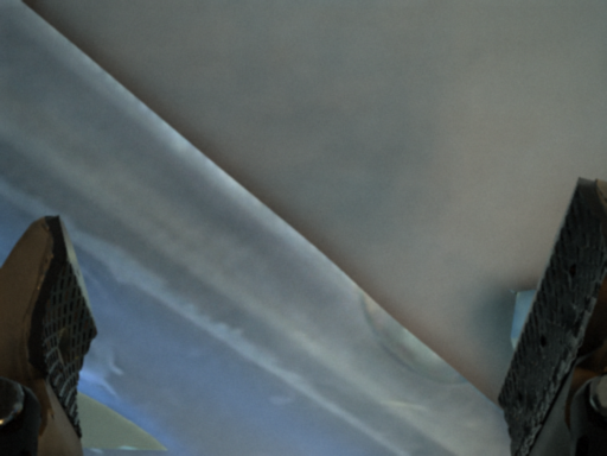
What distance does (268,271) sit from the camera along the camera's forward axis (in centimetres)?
18.2

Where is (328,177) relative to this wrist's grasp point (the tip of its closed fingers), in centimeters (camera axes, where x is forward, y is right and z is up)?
(4.0, 0.6, 1.0)

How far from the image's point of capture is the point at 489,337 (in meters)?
0.217

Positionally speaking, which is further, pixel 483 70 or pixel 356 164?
pixel 356 164

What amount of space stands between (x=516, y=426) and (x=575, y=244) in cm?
4.6

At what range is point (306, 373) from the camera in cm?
20.8

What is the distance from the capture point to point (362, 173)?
170 millimetres

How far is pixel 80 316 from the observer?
0.117 meters

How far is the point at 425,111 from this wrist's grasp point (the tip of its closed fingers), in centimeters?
4.5

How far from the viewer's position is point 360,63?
0.148m

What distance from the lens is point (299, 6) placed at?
13.9 centimetres

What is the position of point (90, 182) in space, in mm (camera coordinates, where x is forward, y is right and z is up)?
(160, -53, 11)

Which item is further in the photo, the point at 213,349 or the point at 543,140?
the point at 213,349

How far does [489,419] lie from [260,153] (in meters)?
0.138

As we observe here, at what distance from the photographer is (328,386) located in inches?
8.38

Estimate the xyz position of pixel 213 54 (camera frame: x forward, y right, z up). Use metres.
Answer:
(0.147, -0.020, 0.040)

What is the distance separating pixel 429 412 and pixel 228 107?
5.19 inches

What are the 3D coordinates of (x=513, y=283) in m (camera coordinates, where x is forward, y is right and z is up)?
(0.198, 0.064, -0.017)

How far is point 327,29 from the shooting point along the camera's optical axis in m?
0.142

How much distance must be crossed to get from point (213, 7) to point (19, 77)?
0.046 meters

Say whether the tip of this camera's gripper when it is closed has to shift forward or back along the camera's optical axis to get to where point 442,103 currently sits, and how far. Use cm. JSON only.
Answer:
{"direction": "forward", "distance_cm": 2.3}

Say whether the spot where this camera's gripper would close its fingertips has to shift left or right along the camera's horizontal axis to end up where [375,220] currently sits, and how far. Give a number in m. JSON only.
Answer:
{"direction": "right", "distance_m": 0.019}

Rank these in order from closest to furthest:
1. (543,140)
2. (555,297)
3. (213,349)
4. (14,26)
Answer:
(555,297)
(14,26)
(543,140)
(213,349)

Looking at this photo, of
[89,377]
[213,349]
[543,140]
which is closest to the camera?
[543,140]

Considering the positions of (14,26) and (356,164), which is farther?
(356,164)

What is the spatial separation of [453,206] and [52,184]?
0.343ft

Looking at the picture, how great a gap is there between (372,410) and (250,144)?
108mm
